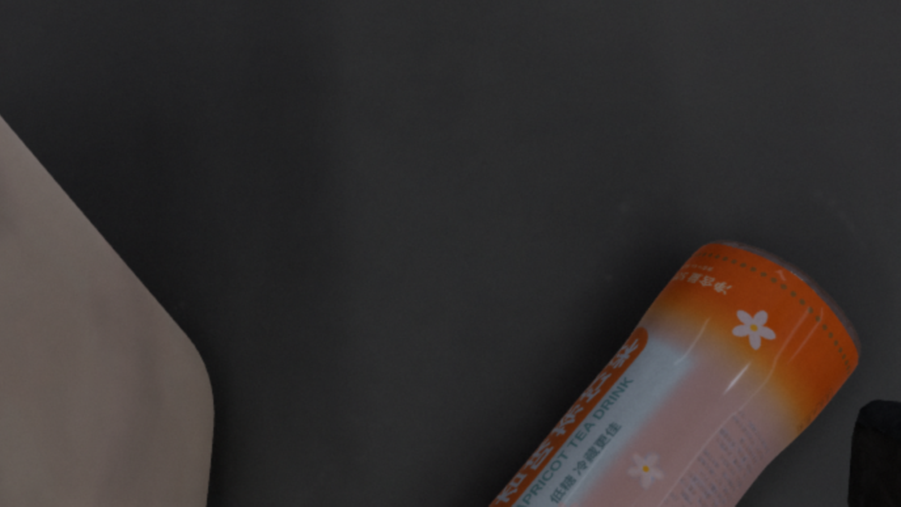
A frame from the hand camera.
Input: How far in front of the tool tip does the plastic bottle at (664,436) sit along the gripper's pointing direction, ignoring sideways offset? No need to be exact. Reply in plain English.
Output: The axial distance from the jaws to the plastic bottle at (664,436) is 14 cm.
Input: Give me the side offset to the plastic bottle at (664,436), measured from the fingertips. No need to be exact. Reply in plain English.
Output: Lining my fingers up with the plastic bottle at (664,436) takes a sideways move of 8 cm to the right.
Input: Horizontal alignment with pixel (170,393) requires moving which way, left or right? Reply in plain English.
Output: In this image, pixel (170,393) sits on the gripper's left.
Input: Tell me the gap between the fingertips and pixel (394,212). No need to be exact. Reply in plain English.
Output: From the fingertips, the distance to pixel (394,212) comes to 35 cm.
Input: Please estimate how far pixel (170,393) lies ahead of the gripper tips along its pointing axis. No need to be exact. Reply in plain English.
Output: Pixel (170,393) lies ahead of the gripper tips, along the gripper axis, by 14 cm.
